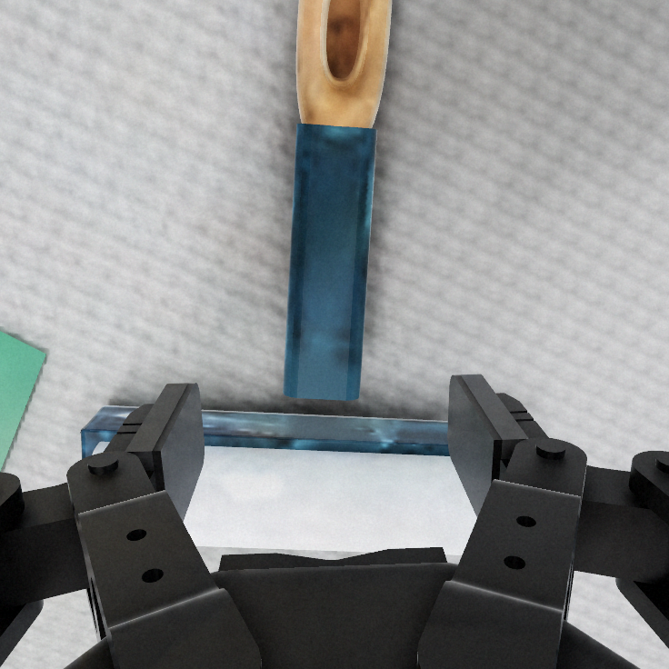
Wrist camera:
**Now find how far the point at column 522, row 446 is from the lint roller @ column 334, row 306. In metres, please.**
About 0.106 m

**Is it the point at column 464, row 301 or the lint roller @ column 334, row 306 that's closer to the camera?**
The lint roller @ column 334, row 306

**Tell me the distance between the point at column 464, row 301 and the point at column 470, row 568. In metres, please.**
About 0.176 m

**Depth reading at the point at column 514, row 345, in metres?**
About 0.247 m

**Along the viewing direction, how far away is the point at column 653, row 305, in metres?**
About 0.244 m

**How far does the camera sit from the point at column 522, row 446, in metres?**
About 0.112 m

